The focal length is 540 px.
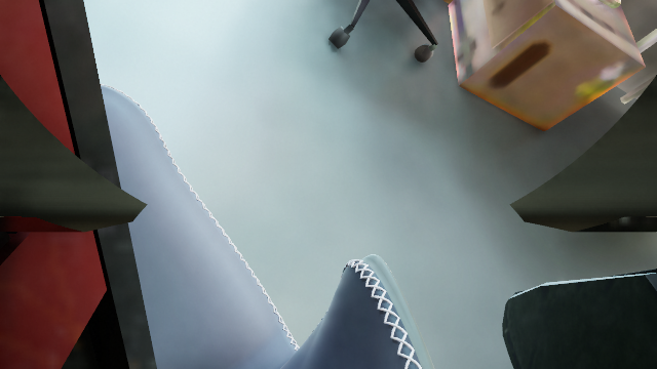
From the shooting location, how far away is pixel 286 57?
163.6 cm

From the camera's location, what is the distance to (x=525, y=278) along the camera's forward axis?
1.767m

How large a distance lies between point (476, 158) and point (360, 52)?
0.563 metres

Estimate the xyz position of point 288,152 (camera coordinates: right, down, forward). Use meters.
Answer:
(-0.108, -0.088, 1.462)

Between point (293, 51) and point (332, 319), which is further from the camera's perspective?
point (293, 51)

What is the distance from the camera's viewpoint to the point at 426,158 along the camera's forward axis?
70.04 inches

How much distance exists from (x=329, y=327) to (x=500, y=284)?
1420 millimetres

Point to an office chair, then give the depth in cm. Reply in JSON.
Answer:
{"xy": [425, 50], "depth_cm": 198.6}

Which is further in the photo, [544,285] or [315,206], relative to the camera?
[315,206]

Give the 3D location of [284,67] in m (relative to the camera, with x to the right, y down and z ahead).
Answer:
(-0.131, -0.352, 1.611)

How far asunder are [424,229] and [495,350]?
39.7cm

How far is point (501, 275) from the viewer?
1.708 m

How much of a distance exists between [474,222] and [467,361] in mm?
474

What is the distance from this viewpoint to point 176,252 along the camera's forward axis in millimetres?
574

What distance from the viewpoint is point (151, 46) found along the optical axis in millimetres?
1375

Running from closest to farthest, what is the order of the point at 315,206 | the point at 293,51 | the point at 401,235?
the point at 315,206, the point at 401,235, the point at 293,51

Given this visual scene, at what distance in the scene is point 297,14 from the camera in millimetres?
1761

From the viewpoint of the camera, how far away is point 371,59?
6.128 feet
